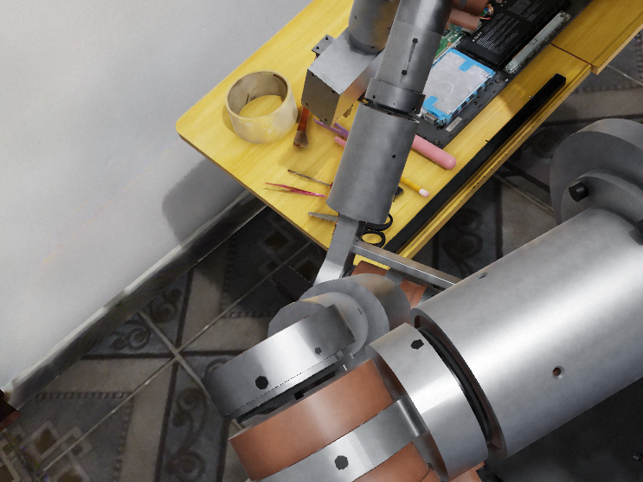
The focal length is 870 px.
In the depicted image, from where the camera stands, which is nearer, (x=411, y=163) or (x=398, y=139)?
(x=398, y=139)

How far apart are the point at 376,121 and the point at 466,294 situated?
1.120 ft

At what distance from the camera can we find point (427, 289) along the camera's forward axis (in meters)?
0.800

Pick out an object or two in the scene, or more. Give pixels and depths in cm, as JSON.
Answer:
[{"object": "long black bar", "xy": [522, 118], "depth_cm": 110.8}, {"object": "hard drive", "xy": [449, 98], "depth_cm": 113.8}, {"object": "large pink brush", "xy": [441, 157], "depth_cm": 109.1}, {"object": "beige tape roll", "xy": [264, 80], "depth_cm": 118.4}, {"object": "laptop battery", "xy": [500, 30], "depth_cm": 117.8}]

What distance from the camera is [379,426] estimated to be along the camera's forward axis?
0.424m

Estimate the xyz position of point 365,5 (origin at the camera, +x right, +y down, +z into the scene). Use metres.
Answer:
(0.041, -0.218, 0.809)

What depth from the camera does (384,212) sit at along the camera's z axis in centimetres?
79.8

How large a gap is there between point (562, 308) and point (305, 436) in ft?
0.471

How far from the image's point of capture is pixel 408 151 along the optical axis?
79.0 centimetres

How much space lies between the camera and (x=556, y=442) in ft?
3.571

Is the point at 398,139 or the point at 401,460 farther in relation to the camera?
the point at 398,139

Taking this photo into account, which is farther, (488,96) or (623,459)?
(488,96)

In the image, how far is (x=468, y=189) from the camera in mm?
1080

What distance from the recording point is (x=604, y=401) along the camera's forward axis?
1106 millimetres

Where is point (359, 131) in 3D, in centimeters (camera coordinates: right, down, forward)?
(3.4, -9.8, 77.8)

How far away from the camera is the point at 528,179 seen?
5.498ft

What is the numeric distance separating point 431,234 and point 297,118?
258 mm

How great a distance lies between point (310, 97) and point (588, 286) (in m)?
0.535
